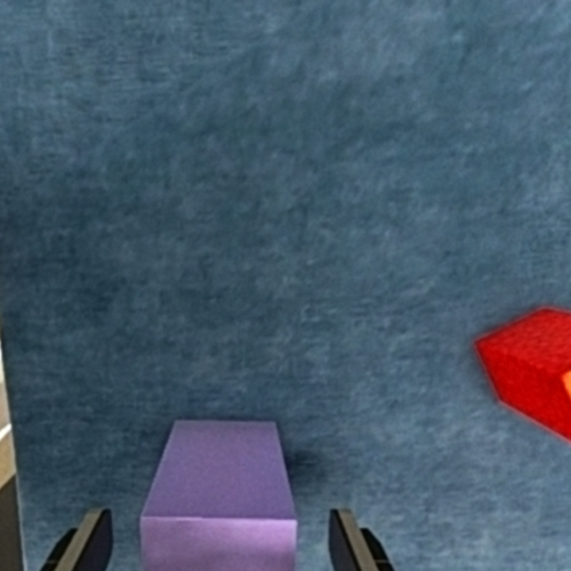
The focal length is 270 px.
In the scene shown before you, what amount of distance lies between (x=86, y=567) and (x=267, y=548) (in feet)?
0.193

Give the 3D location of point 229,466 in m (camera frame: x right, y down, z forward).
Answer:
(-0.028, 0.072, 0.100)

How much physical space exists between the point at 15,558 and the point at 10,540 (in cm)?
3.2

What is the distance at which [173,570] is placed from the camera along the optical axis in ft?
0.255

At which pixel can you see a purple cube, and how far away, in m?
(205, 546), 0.079 m

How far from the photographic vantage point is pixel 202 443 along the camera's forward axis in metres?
0.109

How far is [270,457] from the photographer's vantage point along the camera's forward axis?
10.9 cm

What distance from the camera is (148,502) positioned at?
0.078m

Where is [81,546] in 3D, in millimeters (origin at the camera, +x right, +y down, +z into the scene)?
(-71, 86, 71)

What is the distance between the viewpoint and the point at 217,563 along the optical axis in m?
0.081

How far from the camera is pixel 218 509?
0.082 meters

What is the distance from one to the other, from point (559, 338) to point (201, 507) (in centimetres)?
14.9

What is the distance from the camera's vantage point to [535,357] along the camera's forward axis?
128 mm

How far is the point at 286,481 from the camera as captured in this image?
0.099m

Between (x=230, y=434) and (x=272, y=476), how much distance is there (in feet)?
0.092
